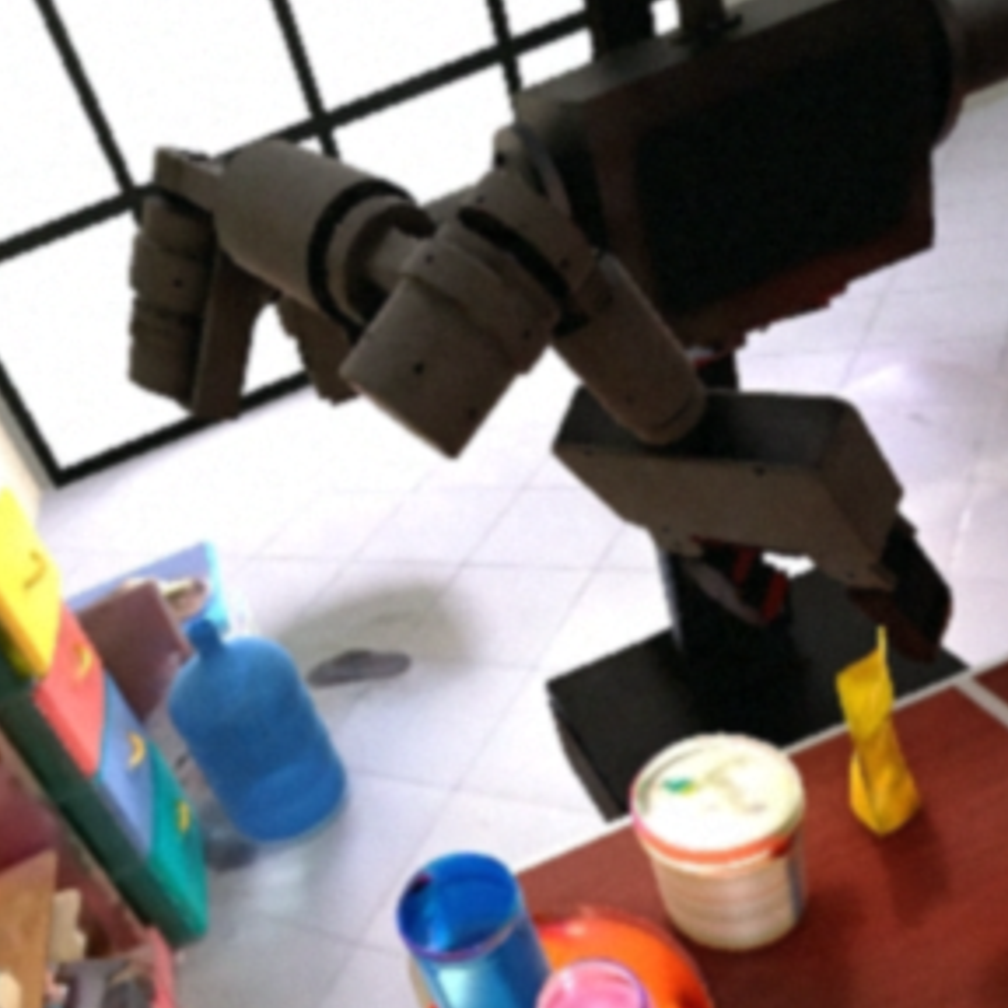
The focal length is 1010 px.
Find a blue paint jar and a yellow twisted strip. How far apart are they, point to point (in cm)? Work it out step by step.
Blue paint jar: at (488, 999), depth ≈ 76.2 cm
Yellow twisted strip: at (873, 750), depth ≈ 83.7 cm
Offset across the image ≈ 36.9 cm
Depth offset = 83.7 - 76.2 = 7.5 cm
Total distance = √(offset across the image² + depth offset²) = √(36.9² + 7.5²) = 37.7 cm
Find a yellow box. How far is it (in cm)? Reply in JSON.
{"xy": [1, 554], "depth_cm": 164.4}
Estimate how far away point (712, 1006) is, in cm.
78.3
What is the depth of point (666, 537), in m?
0.694
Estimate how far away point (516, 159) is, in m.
0.901
